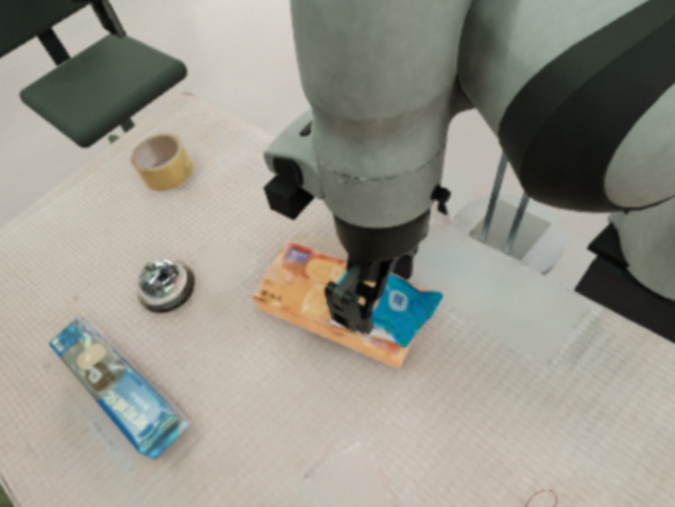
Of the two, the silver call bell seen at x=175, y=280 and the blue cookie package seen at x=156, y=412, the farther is the silver call bell.
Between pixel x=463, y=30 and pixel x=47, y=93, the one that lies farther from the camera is pixel x=47, y=93.
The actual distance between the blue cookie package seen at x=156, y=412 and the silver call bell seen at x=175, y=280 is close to 19 centimeters.
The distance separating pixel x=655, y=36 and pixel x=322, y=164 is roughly 17 centimeters.
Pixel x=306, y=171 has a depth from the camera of 32 centimeters.
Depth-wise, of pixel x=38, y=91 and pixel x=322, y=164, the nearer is pixel x=322, y=164.
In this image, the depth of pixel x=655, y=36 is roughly 16 centimeters.
